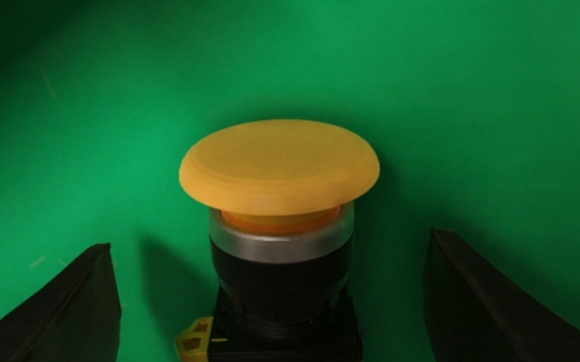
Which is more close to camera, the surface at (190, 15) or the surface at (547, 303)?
The surface at (190, 15).
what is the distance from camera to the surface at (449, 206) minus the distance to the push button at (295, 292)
29 millimeters.
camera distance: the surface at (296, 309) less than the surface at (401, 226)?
Yes.
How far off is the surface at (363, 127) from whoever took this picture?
127 millimeters.
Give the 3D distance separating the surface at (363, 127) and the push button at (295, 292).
42 millimeters.
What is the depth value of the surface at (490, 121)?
127 millimeters.
